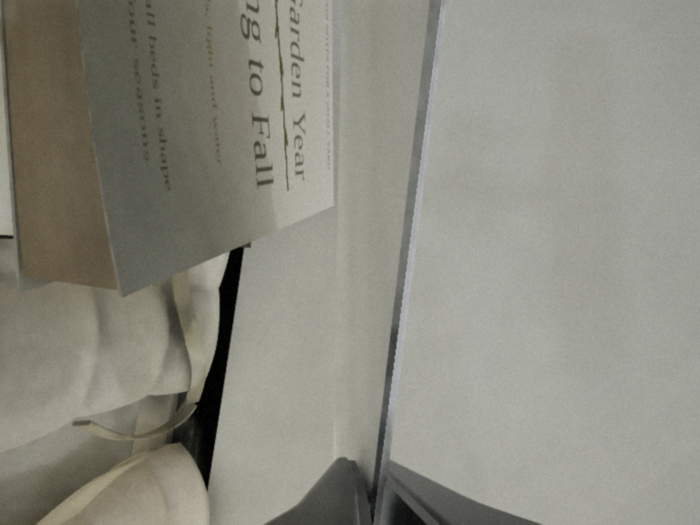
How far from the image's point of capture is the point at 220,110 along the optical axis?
0.620 ft

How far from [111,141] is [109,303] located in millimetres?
157

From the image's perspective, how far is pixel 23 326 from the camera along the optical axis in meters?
0.21

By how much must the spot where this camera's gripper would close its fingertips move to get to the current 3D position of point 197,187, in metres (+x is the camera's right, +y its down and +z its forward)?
(-0.046, -0.056, 0.081)

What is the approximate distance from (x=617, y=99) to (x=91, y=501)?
36.9 centimetres

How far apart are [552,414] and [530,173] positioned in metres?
0.14

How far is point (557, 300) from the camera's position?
1.197ft

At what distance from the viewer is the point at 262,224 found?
0.730 feet

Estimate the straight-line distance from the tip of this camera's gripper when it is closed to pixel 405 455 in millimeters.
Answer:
302

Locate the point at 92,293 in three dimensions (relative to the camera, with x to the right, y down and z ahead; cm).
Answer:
(-11.8, 1.4, 26.7)

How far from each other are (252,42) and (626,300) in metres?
0.26

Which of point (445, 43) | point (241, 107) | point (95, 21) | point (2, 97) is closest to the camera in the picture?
point (95, 21)

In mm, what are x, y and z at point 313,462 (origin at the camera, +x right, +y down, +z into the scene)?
(-24, 131, 390)

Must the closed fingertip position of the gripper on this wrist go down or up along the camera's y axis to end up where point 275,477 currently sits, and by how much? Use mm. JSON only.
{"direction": "down", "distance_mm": 109}

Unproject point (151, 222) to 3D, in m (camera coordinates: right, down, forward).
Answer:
(-0.050, -0.010, 0.149)

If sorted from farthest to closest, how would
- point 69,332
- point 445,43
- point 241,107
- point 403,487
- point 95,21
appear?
point 445,43 → point 69,332 → point 241,107 → point 95,21 → point 403,487

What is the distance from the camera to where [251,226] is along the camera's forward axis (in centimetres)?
21.1

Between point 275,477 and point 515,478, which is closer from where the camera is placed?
point 515,478

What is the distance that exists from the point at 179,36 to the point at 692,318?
0.32m

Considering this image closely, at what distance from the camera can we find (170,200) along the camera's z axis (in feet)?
0.52

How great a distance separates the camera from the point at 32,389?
0.701ft

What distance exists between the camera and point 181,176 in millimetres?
164

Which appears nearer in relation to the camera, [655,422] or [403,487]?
[403,487]

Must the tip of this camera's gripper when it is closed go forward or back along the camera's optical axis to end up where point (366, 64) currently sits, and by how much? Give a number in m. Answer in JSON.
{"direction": "back", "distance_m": 0.021}

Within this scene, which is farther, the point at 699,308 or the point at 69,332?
the point at 699,308

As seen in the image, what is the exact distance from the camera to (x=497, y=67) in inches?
14.82

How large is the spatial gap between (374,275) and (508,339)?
1.063ft
